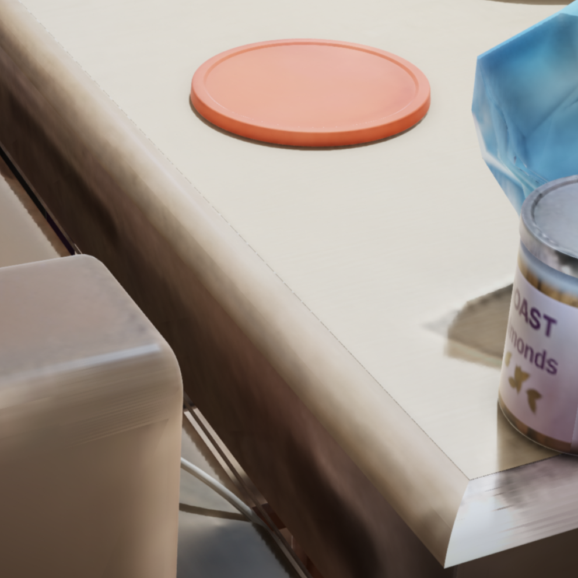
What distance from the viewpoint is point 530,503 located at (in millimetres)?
661

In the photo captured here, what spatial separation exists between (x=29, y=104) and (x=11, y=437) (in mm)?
611

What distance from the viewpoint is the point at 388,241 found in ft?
2.788

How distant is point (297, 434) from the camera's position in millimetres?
814

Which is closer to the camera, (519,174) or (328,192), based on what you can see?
(519,174)

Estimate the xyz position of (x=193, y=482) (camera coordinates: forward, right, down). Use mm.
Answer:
(792, -49, 100)

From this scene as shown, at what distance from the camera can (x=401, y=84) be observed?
101.7 centimetres

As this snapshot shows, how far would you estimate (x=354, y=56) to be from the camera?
1058 mm

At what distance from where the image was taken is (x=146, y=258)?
985mm

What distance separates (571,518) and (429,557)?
71 mm

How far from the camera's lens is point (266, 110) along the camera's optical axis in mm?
976

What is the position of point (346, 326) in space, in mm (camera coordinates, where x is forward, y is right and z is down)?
(772, 29, 19)

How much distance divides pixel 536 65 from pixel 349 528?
0.248m

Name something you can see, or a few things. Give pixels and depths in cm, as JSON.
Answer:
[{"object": "orange round lid", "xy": [309, 92], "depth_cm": 100.2}]

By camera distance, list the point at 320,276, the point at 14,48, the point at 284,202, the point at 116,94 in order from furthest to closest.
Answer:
the point at 14,48 > the point at 116,94 > the point at 284,202 > the point at 320,276

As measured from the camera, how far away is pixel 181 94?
101.6cm

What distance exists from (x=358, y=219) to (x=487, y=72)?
14.4cm

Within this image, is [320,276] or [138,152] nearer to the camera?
[320,276]
